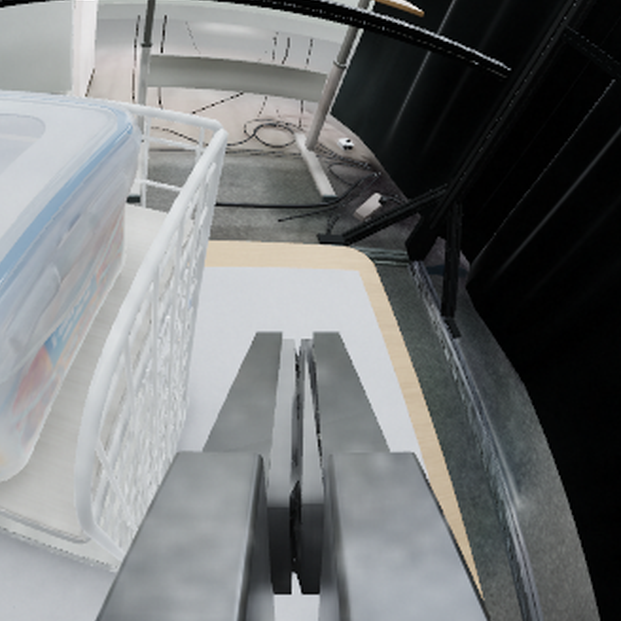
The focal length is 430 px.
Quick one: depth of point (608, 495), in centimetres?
about 95.8 centimetres
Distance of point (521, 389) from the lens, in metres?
about 1.335 metres
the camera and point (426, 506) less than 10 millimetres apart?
nope
